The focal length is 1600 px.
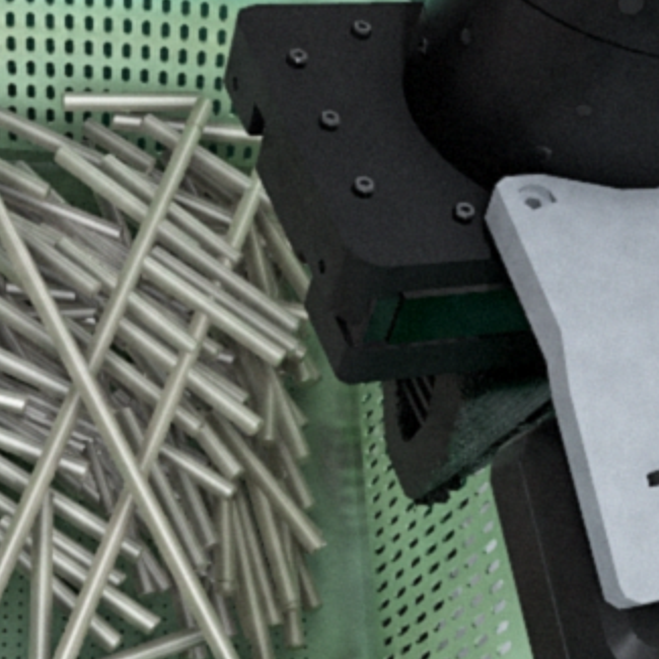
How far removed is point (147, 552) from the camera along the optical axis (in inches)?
18.59

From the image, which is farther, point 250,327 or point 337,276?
point 250,327

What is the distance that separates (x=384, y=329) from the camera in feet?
0.826

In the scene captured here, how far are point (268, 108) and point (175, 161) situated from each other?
0.832 feet

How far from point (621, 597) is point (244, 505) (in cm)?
27.4

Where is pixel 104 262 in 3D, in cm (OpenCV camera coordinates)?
(-7.1, -2.1, 51.0)

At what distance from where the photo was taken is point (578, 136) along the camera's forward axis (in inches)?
9.73

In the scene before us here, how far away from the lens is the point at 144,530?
18.80 inches

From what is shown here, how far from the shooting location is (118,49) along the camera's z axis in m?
0.521

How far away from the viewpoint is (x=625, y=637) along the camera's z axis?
0.224m

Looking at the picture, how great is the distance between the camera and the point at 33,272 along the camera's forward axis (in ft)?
1.567

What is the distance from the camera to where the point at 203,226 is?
20.06 inches

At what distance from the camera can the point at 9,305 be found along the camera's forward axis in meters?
0.484

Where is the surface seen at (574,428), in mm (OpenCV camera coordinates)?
(34, 14, 224)

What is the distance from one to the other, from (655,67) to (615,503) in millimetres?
65

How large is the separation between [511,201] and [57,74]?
0.308 m

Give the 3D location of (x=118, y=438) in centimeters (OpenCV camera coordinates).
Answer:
(-6.1, 3.2, 46.2)

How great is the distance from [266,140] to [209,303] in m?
0.225

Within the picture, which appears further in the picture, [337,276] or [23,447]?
[23,447]

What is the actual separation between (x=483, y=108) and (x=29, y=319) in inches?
10.19
